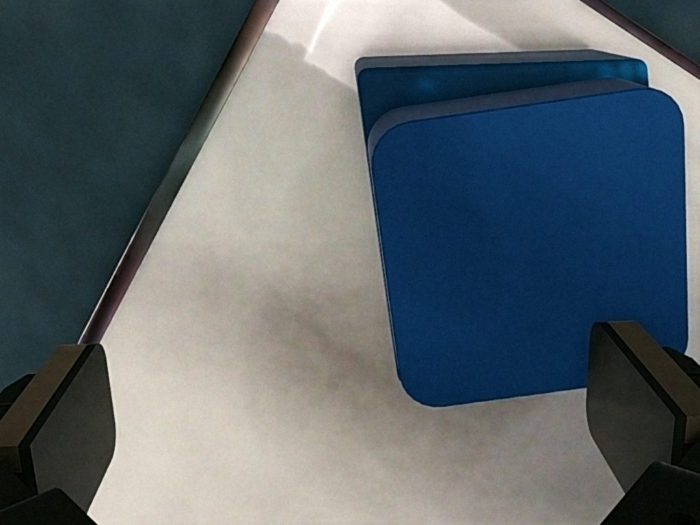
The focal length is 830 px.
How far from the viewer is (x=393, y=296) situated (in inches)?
6.83

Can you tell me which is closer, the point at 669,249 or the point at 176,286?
the point at 669,249

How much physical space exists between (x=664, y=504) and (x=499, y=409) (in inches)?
6.57

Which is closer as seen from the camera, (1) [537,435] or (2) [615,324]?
(2) [615,324]

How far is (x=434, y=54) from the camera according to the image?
21.6cm

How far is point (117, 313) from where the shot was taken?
23.7 centimetres

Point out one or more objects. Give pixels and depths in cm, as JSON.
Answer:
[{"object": "blue block", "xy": [506, 217], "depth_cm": 16.9}]

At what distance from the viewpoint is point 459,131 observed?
0.163 metres

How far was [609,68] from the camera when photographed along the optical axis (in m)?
0.181

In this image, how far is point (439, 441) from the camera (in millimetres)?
250

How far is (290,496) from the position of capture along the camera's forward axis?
0.839 feet

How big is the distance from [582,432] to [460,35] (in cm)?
12.2

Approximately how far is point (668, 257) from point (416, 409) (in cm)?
9.9

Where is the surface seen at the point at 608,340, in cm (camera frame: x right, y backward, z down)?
(4.3, -13.8, 1.3)

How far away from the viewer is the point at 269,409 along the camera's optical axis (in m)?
0.246

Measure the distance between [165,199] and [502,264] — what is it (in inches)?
3.91

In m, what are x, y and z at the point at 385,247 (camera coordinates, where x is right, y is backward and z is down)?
(0.007, -0.170, -0.003)

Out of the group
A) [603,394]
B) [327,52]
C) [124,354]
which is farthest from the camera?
[124,354]
